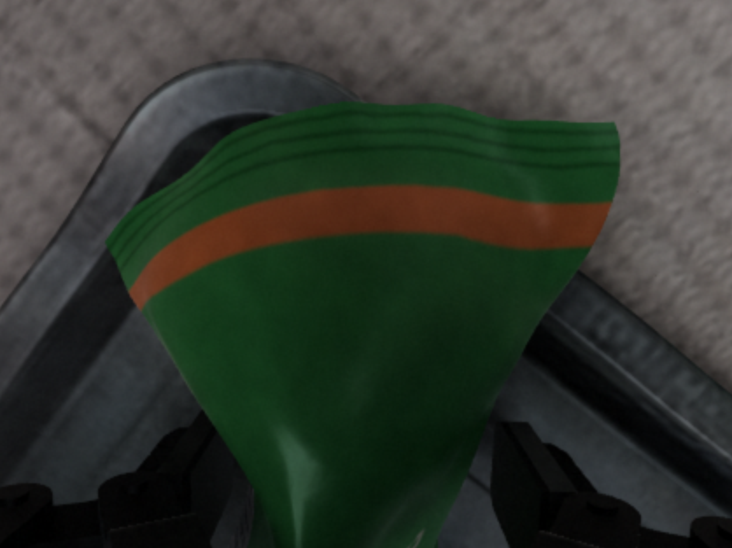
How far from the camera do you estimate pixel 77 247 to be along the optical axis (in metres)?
0.138

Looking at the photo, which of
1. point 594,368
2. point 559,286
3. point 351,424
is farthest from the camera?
point 594,368

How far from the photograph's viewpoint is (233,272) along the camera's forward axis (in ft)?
0.330

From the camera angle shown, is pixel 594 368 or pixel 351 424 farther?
pixel 594 368

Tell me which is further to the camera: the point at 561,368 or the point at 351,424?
the point at 561,368

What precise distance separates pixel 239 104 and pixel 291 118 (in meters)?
0.019

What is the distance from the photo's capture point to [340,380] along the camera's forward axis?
0.091 meters

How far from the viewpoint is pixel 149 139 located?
133 mm

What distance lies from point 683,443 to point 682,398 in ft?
0.048

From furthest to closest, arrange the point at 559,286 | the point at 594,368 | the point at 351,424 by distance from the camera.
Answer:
the point at 594,368 > the point at 559,286 > the point at 351,424

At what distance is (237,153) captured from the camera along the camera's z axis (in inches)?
4.58

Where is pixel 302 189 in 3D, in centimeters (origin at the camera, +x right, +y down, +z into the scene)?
(-1.2, -1.5, 11.2)

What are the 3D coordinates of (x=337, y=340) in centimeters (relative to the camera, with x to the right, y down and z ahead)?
(-0.5, 1.0, 9.5)

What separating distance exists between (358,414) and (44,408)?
10.7 cm

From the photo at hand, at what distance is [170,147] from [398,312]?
0.223 feet

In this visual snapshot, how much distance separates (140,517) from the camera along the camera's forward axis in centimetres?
9.5

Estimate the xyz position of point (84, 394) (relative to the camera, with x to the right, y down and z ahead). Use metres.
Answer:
(-0.075, 0.032, 0.160)

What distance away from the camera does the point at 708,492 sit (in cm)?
16.4

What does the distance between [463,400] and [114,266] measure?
88mm

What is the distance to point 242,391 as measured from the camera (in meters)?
0.091

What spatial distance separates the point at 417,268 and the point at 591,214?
1.55 inches

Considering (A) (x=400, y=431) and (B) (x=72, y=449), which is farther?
(B) (x=72, y=449)

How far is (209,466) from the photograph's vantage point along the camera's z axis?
126 mm
